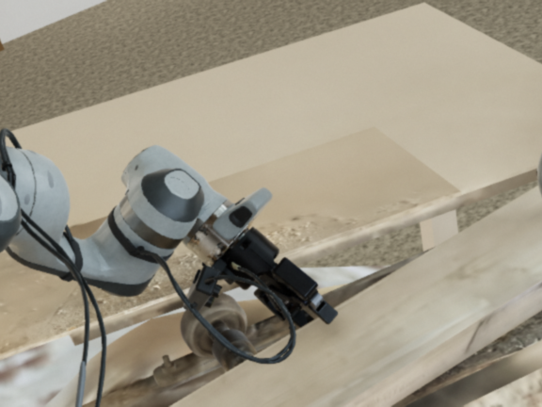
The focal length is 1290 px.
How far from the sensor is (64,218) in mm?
1510

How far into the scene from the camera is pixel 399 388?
1674 mm

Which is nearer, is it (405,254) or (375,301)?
(375,301)

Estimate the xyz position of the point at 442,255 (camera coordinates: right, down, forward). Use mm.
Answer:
(240, 73, 1810)

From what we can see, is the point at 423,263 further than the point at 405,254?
No

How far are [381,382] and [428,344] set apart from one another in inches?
3.33

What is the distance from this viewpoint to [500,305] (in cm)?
171.1

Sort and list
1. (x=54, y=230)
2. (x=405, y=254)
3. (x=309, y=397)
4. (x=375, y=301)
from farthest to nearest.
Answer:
(x=405, y=254), (x=375, y=301), (x=309, y=397), (x=54, y=230)

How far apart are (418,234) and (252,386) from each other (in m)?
1.988

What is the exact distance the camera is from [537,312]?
1.758m

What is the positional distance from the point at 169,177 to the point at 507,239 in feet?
1.600

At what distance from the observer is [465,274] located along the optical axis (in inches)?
69.72

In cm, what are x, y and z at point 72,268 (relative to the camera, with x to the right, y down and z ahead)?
(-20.3, 6.6, 132.1)

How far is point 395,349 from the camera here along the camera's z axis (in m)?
1.688

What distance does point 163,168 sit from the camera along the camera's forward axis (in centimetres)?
172.6

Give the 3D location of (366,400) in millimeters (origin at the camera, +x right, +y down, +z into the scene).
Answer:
(122, 252, 1650)

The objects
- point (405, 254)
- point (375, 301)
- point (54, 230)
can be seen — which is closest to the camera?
point (54, 230)

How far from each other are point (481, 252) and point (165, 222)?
455 mm

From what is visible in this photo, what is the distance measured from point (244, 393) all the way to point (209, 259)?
18.9 centimetres

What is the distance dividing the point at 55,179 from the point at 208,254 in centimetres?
31.6

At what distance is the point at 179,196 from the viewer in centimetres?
165.9

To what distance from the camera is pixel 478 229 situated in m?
1.838

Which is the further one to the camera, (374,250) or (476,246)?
(374,250)
